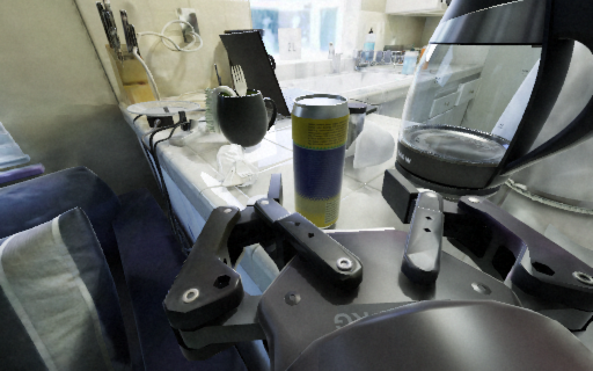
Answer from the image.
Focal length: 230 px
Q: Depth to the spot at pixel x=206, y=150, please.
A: 487 millimetres
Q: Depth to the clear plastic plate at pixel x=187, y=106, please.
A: 710 millimetres
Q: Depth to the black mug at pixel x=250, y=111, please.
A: 439 millimetres
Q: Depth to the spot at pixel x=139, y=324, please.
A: 499 millimetres
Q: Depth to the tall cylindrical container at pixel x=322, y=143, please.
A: 209 millimetres
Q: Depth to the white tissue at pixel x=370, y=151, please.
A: 339 millimetres
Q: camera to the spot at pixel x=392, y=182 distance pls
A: 149 millimetres
